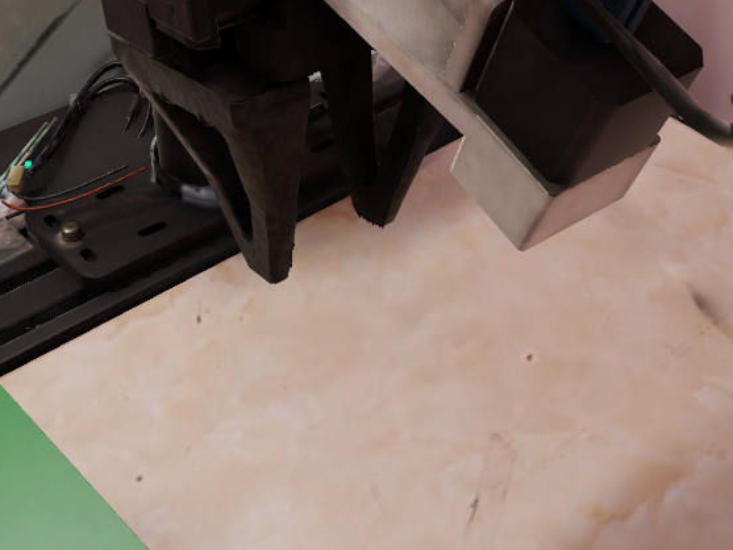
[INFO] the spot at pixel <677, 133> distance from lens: 62.5 centimetres.
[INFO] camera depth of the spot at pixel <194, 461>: 43.7 centimetres.
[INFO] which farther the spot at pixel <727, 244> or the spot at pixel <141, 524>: The spot at pixel <727, 244>.
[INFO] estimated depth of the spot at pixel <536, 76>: 19.9 centimetres.
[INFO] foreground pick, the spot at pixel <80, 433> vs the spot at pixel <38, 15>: The spot at pixel <80, 433>.
